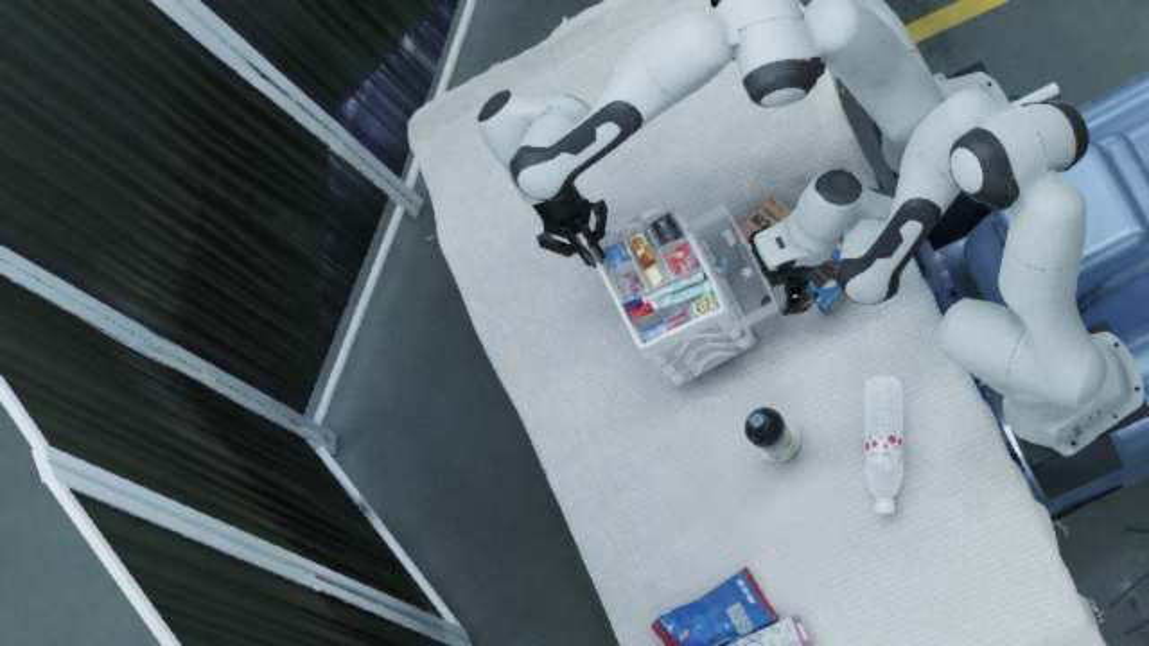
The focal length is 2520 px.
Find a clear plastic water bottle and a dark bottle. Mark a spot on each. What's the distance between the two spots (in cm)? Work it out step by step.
Clear plastic water bottle: pixel (885, 480), depth ≈ 405.2 cm
Dark bottle: pixel (781, 447), depth ≈ 407.4 cm
Gap in the image plane ≈ 17.3 cm
Depth gap = 407.4 - 405.2 = 2.2 cm
Straight-line distance = √(gap in the image plane² + depth gap²) = √(17.3² + 2.2²) = 17.4 cm
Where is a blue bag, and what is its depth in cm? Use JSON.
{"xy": [715, 614], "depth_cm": 410.0}
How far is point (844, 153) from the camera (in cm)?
427.6
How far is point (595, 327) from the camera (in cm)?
432.5
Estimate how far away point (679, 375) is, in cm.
421.6
